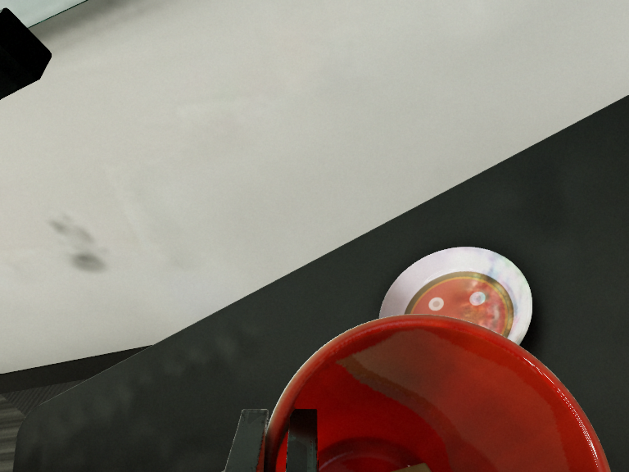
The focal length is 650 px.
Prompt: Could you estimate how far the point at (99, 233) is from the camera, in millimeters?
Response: Approximately 1216 millimeters

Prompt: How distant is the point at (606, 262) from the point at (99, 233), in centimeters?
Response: Approximately 102.7 centimeters

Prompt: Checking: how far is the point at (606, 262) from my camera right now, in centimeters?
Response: Approximately 35.8 centimeters

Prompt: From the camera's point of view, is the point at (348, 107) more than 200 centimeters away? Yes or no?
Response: No

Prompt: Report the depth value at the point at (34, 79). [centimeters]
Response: Approximately 28.0 centimeters

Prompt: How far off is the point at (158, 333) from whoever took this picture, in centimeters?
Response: Approximately 151.1 centimeters

